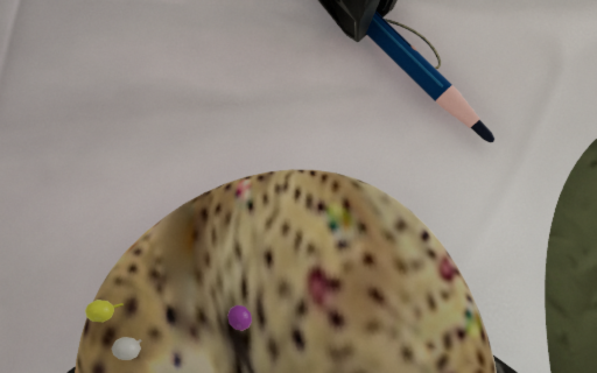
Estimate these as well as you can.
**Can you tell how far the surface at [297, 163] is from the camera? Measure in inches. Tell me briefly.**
The distance between the lens and the surface at [297, 163] is 5.1 in.

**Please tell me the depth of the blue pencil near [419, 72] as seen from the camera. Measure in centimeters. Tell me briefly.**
The blue pencil near [419, 72] lies at roughly 12.8 cm from the camera.

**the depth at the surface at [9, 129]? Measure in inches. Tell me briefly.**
From where the picture was taken, the surface at [9, 129] is about 5.2 in away.

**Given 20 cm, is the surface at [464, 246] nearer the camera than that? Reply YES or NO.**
YES

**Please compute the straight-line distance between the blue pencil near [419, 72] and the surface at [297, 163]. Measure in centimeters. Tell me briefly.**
From the blue pencil near [419, 72] to the surface at [297, 163] it is 4.7 cm.

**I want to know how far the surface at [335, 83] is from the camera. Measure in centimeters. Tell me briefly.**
From the lens, the surface at [335, 83] is about 13.6 cm away.

